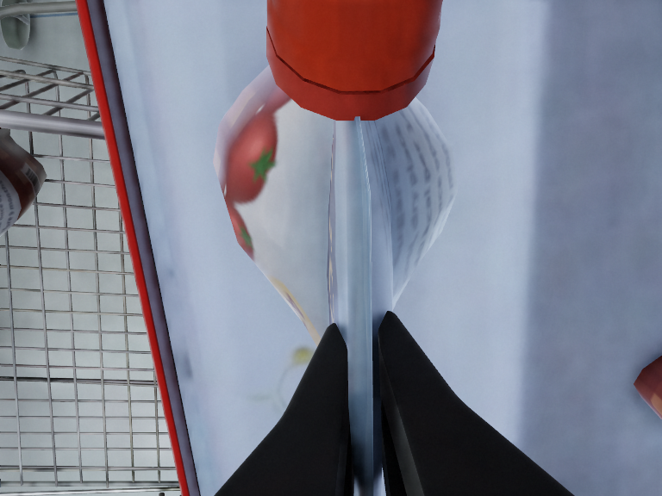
Q1. The wire shopping cart located at [79, 129] closer than point [188, 256]?
1) Yes 2) No
A1. 2)

Q2. Camera-to-point [222, 9] range?
1) 12.1 centimeters 2) 23.8 centimeters 3) 46.9 centimeters 4) 6.1 centimeters
A2. 2)

Q3. Depth reading at point [457, 458]?
1) 11.6 centimeters 2) 20.1 centimeters 3) 6.7 centimeters
A3. 3)

Q4. Please report the distance between the lens and point [537, 190].
1) 62.5 centimeters 2) 28.6 centimeters
A4. 2)

Q5. I'd like the distance from the camera to point [58, 395].
1) 124.1 centimeters 2) 58.3 centimeters
A5. 1)

